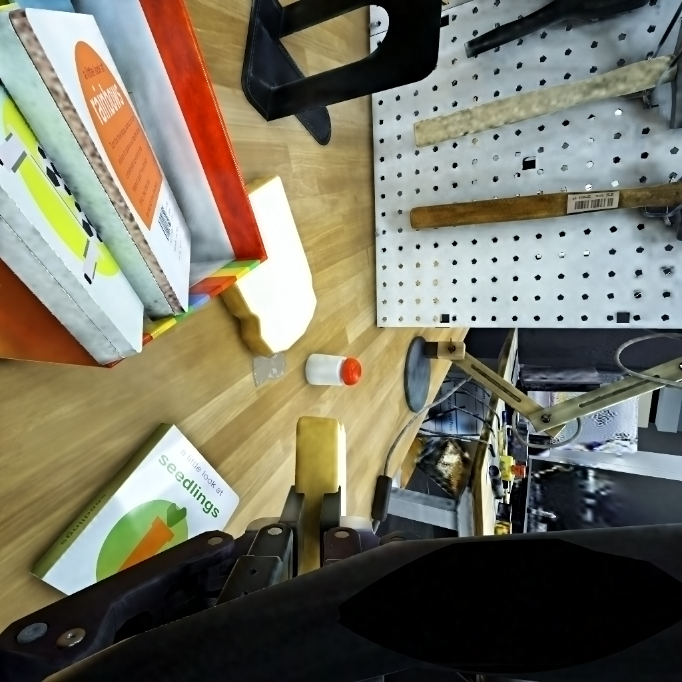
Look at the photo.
Camera-to-black pliers located at 608,7 range? Measure in mm. Reply in plain English. The black pliers located at 608,7 have a depth from the camera of 405mm.
What's the straight distance from pixel 541,100 over to the book located at 101,173? Measure in mm. Reply in plain English. Going straight from pixel 541,100 to the book located at 101,173 covers 464mm.
In this picture, how far from the camera is the book located at 101,173? Measure in mm. Reply in plain English. The distance between the lens and the book located at 101,173 is 126mm.
Where along the depth axis is the black bookend located at 270,87, counting from the camera? Measure in mm. Reply in plain English. The depth of the black bookend located at 270,87 is 361mm.
Say the depth of the hammer located at 425,220. Measure in mm. Reply in plain English. From the lens, the hammer located at 425,220 is about 507mm away.
From this vantage point, how far off is pixel 455,253? Measure in mm. Reply in plain English. From where the picture was taken, pixel 455,253 is about 528mm away.
